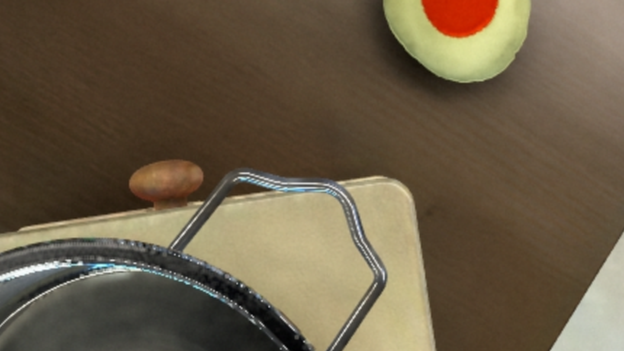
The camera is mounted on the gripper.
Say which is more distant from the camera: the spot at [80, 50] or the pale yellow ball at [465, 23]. The spot at [80, 50]
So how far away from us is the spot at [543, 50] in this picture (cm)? 30.8 cm
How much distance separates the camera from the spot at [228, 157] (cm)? 31.7 cm
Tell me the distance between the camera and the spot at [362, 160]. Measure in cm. 31.4 cm
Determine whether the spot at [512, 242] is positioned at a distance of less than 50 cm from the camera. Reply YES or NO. YES
